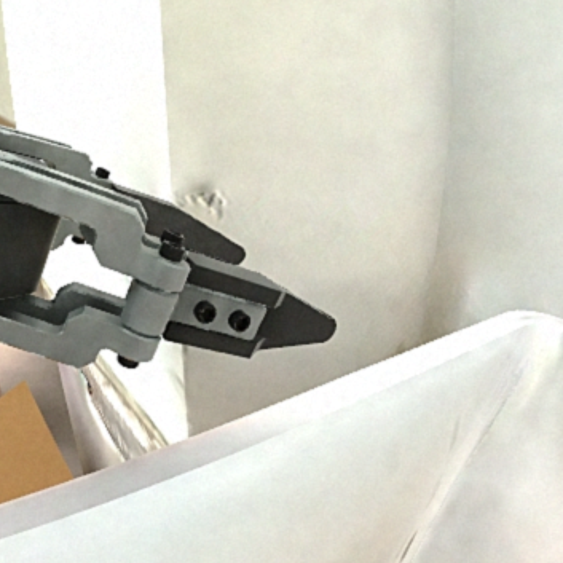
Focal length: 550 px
<question>Depth reading at the point at column 107, row 343? Answer in a sentence.</question>
<answer>It's roughly 0.111 meters from the lens.</answer>
<question>What distance separates the point at column 501, row 240 from the camera? Answer in a sentence.</question>
<answer>It's 0.391 meters away.</answer>
<question>depth of the point at column 117, row 469
Answer in a sentence.</question>
<answer>It's 0.160 meters away.</answer>
<question>Say the depth of the point at column 350, row 230. Tell me briefly.</question>
<answer>Estimated at 0.379 meters.</answer>
<question>From where this photo was taken, how far away is the point at column 378, row 460? Answer in a sentence.</question>
<answer>It's roughly 0.219 meters from the lens.</answer>
<question>What's the depth to the point at column 243, row 149? Answer in a sentence.</question>
<answer>That's 0.307 meters.</answer>
<question>Tell me the distance from the viewpoint to the point at column 32, row 506. Tell me briefly.</question>
<answer>Approximately 0.142 meters.</answer>
<question>If you stretched a string from the point at column 32, row 506 straight to the point at column 378, row 460, how long would it be? Tell me briefly.</question>
<answer>0.140 meters</answer>
